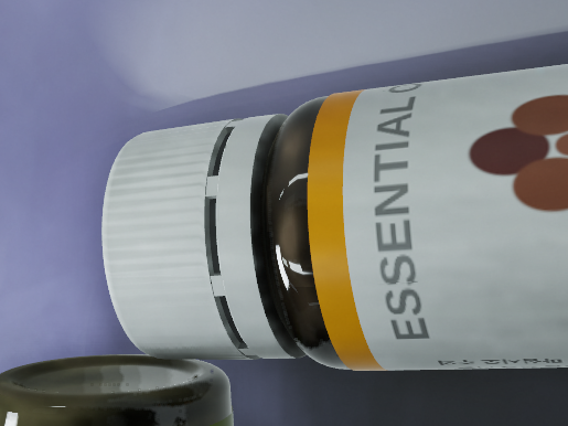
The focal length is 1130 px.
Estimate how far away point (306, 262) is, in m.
0.087
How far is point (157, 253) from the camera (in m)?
0.093
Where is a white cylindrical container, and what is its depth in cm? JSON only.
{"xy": [374, 273], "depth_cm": 8.5}
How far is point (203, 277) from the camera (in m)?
0.092
